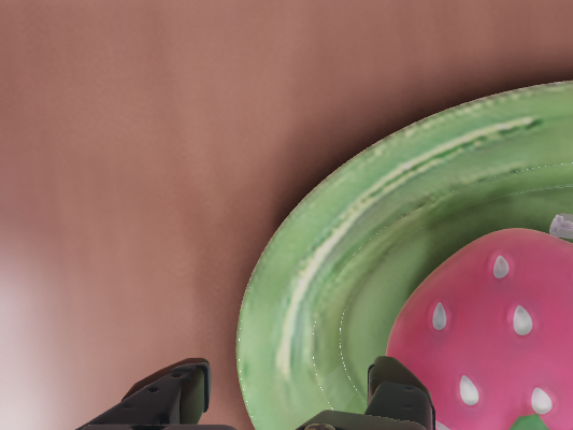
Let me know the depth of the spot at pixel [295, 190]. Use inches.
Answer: 8.5 inches
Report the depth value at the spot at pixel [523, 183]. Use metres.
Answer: 0.209 metres
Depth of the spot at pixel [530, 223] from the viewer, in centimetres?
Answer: 21.4 centimetres
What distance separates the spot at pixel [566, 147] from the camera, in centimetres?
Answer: 20.1 centimetres
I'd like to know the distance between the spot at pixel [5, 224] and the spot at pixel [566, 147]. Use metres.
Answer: 0.170 metres
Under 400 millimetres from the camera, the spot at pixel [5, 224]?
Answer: yes
